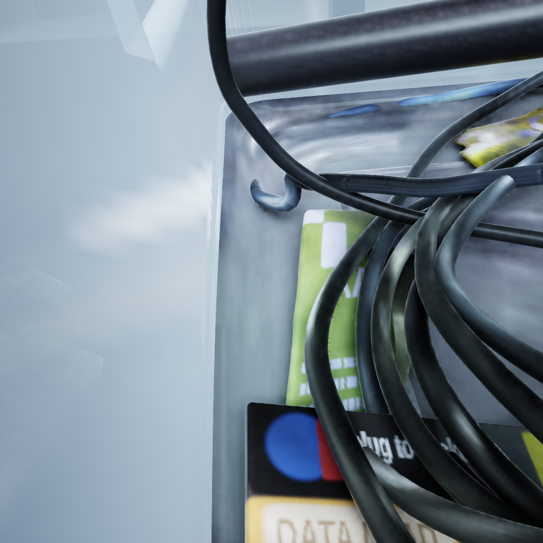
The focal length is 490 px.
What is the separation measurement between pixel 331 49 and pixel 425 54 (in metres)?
0.03

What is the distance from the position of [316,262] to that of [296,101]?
11.8 centimetres

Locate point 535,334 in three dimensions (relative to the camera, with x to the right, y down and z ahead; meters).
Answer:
(0.079, 0.019, 0.147)

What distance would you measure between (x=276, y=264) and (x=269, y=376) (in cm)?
4.8

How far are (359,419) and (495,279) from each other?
0.280ft

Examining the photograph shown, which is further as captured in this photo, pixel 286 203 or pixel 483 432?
pixel 286 203

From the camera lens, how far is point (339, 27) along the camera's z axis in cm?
17.8

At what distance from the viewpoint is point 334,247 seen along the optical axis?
0.543ft

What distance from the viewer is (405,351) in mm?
139

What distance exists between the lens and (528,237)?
154 millimetres

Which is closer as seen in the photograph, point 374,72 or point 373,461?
point 373,461

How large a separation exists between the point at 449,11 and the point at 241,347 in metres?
0.13

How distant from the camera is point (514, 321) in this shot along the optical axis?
0.497 feet

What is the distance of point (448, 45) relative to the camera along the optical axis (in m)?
0.17

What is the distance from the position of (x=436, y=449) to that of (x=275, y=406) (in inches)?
1.29

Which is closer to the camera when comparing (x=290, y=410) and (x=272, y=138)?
(x=290, y=410)

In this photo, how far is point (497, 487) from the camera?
0.08 m

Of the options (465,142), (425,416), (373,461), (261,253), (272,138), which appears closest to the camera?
(373,461)

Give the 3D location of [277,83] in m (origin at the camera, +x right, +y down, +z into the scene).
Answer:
(0.002, -0.073, 0.193)

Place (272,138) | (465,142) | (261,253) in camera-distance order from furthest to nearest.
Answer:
(465,142) → (261,253) → (272,138)

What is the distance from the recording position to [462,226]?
0.414 ft

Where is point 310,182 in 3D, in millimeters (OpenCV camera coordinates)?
(13, -29, 160)

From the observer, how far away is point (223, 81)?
0.462ft
